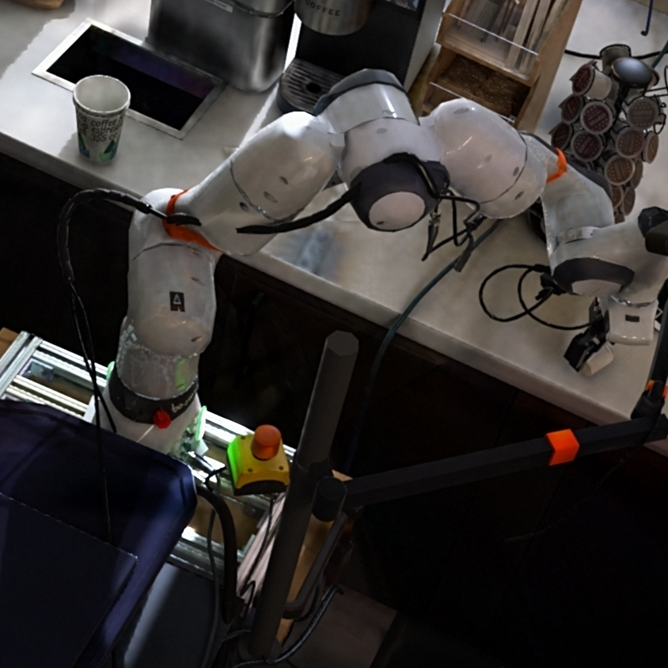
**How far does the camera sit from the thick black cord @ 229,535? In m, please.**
2.12

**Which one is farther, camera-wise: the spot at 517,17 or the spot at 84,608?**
spot at 517,17

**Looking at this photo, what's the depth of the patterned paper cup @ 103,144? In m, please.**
2.46

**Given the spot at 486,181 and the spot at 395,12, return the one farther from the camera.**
spot at 395,12

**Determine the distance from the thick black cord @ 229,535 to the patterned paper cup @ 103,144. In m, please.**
0.71

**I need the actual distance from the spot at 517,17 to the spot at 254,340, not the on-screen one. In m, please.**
0.69

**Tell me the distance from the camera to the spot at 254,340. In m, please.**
2.60

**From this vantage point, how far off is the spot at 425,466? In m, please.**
1.75

